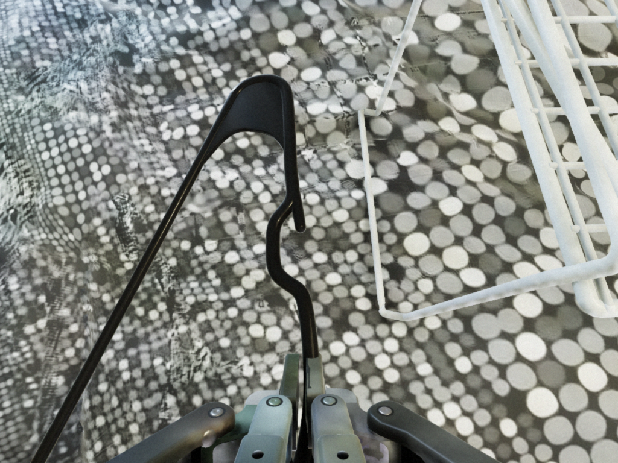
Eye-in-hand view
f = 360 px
The photo places the black clothes hanger located at [262, 112] at a depth of 21.8 centimetres.
Straight-line distance, the white stand located at [533, 34] to the wire shelf located at [565, 236]: 8.4 centimetres.
The range from the camera to point [182, 132] is 39.4 centimetres.
The z-distance from the camera to the white stand located at [533, 34] is 14.7 centimetres.
Depth-wise, of the wire shelf located at [565, 236] and point [602, 38], the nearer is the wire shelf located at [565, 236].
The camera is separated from point [420, 342] by 30.7 centimetres.
The distance from the camera to point [9, 30] comes out to 41.2 centimetres.
Point [93, 249] is at a depth of 35.8 centimetres.
